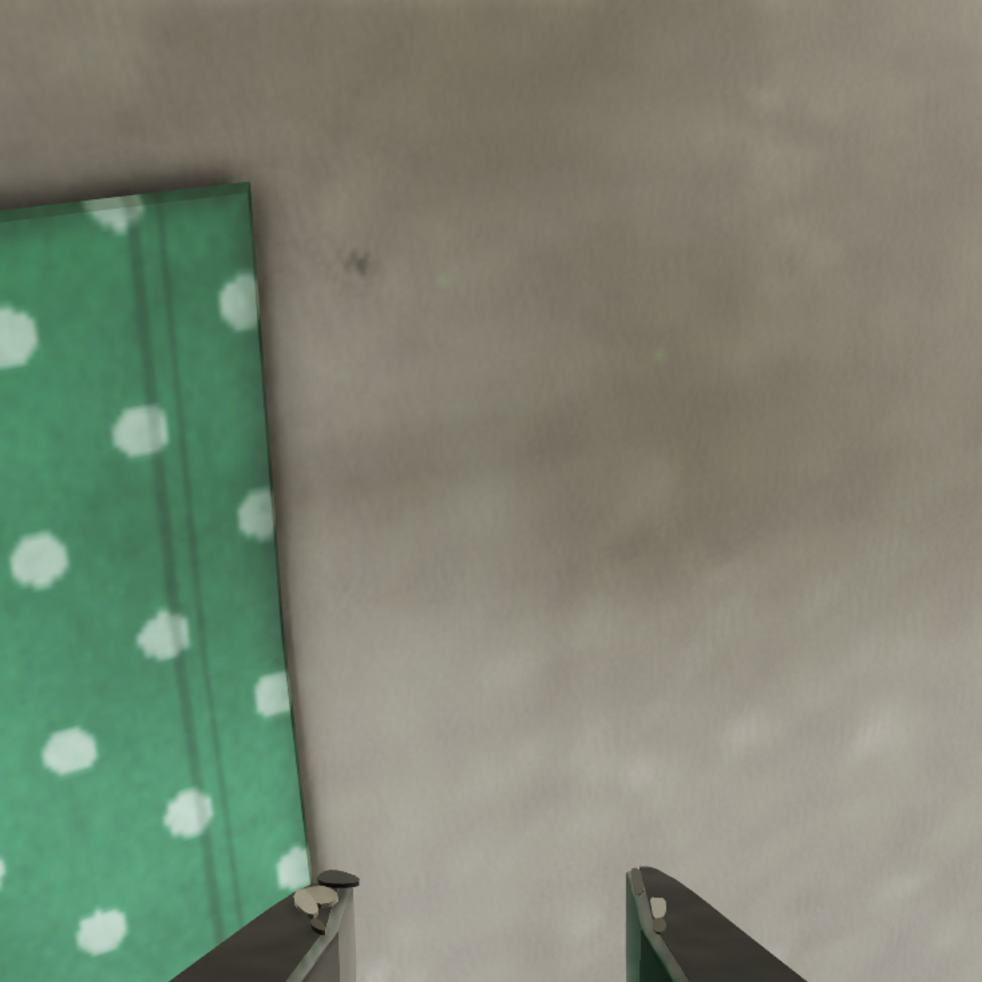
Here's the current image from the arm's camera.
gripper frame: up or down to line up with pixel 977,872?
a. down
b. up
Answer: a
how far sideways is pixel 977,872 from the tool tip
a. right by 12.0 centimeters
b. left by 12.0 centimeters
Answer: a
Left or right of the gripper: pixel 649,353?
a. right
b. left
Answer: a
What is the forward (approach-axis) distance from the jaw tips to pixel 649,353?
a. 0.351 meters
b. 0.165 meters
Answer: b
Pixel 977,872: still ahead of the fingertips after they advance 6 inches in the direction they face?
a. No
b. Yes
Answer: b
